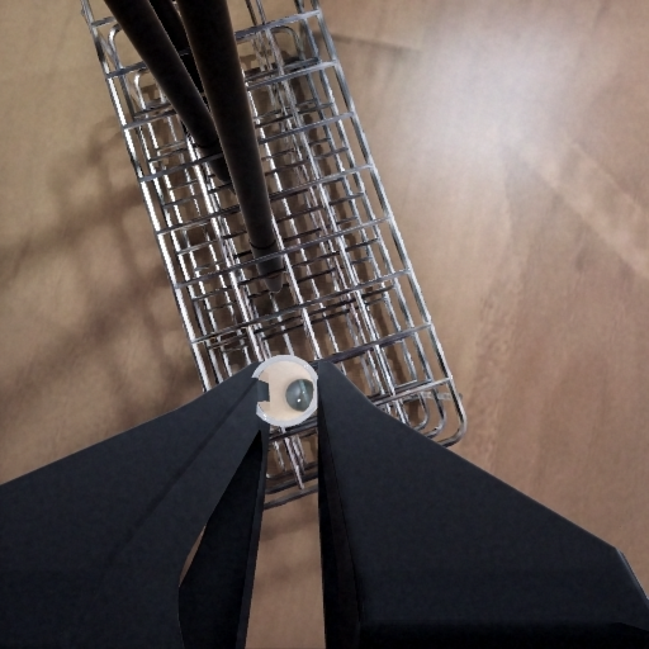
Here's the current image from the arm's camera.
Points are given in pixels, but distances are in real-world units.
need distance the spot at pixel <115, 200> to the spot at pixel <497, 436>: roughly 16.3 centimeters
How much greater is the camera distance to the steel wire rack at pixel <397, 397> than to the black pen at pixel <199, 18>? roughly 5.8 centimeters
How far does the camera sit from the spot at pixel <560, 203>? roughly 20.9 centimeters
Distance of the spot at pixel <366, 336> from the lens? roughly 20.1 centimeters
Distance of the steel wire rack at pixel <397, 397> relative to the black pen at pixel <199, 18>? roughly 9.6 centimeters
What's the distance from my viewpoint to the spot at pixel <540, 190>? roughly 20.9 centimeters
